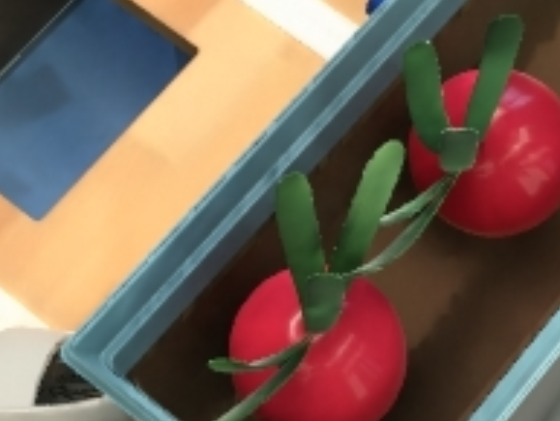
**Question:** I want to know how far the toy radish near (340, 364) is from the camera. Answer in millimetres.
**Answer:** The toy radish near (340, 364) sits about 463 millimetres away.

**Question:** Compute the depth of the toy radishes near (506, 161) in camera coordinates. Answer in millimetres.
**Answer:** 489 millimetres or so.

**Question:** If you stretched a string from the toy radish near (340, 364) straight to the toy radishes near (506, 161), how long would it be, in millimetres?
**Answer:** About 75 millimetres apart.

